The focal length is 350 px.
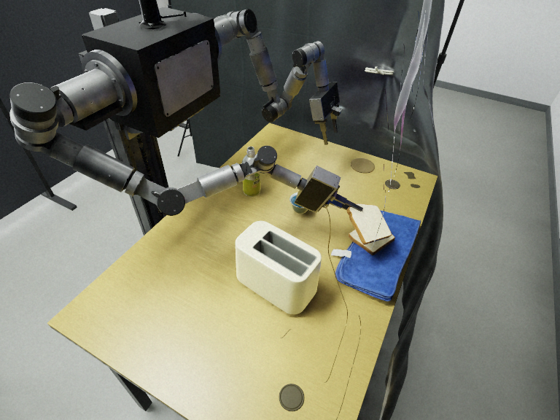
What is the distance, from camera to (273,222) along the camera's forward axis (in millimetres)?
1213

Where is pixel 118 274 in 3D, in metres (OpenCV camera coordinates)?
(-0.481, 0.192, 1.035)

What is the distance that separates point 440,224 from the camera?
4.397 feet

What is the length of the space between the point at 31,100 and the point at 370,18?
1374mm

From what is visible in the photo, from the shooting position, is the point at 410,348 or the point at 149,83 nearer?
the point at 149,83

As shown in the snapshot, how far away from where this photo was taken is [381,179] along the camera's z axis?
1.404m

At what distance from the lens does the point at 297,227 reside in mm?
1197

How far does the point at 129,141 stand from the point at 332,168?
78.4 centimetres

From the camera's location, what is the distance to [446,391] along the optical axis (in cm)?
154.6

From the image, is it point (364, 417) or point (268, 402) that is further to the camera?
point (364, 417)

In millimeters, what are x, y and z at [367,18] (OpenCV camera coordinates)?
(383, -841, 1527)

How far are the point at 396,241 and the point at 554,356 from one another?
125.4 cm

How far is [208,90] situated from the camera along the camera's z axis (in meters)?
1.054

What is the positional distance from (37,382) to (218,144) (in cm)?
167.1

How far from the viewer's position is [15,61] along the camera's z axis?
1841 mm

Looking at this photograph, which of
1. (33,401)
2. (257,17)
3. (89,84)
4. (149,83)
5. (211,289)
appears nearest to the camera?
(89,84)

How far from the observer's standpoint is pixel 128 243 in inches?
81.69

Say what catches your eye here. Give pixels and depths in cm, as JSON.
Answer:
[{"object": "brown round coaster", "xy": [364, 163], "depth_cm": 147.1}, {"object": "blue folded towel", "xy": [357, 273], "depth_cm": 103.3}, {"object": "white toaster", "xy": [288, 286], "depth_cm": 86.8}]
